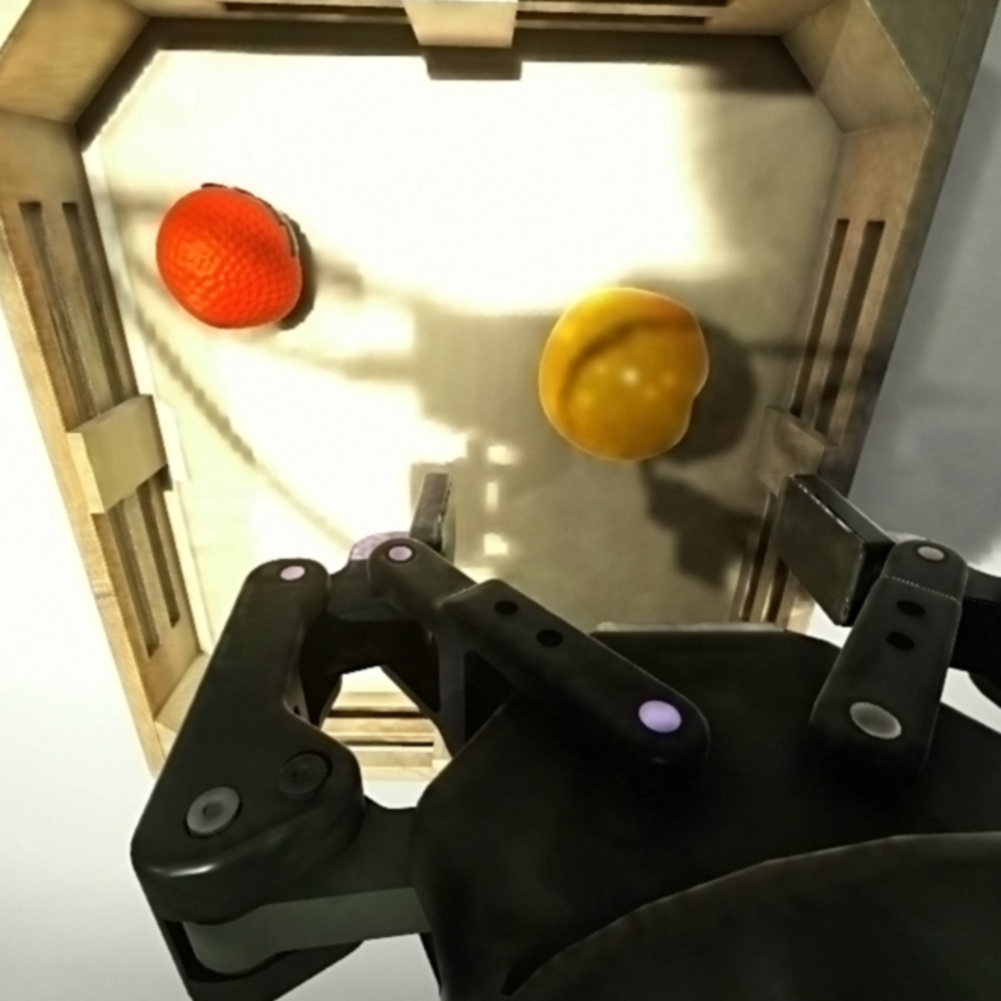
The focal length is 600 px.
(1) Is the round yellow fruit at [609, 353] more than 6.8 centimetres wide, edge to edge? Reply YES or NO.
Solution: NO.
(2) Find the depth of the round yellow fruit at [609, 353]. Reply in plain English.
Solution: The camera is 19.0 centimetres from the round yellow fruit at [609, 353].
